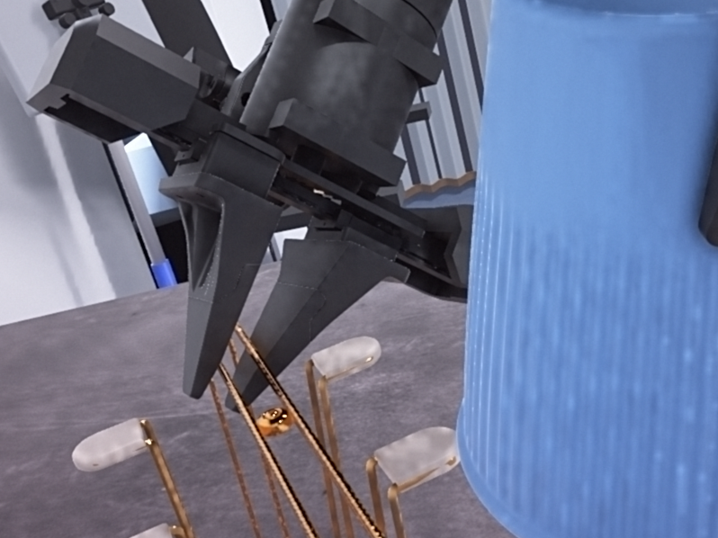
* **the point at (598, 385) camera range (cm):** 15.2
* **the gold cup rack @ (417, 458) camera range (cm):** 27.4
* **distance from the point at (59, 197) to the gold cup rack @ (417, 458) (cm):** 126.4
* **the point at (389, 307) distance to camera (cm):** 76.0
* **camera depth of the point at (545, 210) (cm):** 14.4
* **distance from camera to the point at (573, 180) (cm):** 13.8
